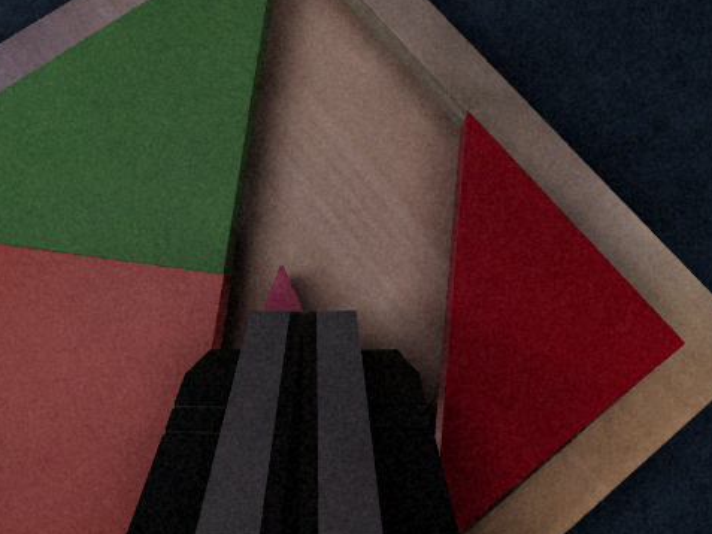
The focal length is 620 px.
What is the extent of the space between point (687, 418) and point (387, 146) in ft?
0.206

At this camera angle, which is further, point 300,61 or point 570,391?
point 300,61

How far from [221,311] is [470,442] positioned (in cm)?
4.2

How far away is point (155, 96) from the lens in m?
0.103

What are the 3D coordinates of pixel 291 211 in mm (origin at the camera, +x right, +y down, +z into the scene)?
(-11, -10, 106)

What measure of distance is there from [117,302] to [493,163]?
6.4 centimetres

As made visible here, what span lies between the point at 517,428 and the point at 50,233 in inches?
3.04

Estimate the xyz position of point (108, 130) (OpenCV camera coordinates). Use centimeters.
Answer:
(-4.1, -2.3, 10.1)

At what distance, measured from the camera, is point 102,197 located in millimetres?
98

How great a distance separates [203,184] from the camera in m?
0.100

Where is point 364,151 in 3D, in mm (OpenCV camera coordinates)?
(2, -20, 109)

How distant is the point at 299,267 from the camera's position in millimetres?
103

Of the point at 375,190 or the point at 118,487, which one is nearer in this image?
the point at 118,487

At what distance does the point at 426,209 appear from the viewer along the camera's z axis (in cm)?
10.7

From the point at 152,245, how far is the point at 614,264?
0.072 m

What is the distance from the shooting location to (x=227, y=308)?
10.1cm

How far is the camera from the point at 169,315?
0.307 feet

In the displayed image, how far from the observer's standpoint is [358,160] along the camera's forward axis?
0.109 m

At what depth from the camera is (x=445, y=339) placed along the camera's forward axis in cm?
9.8
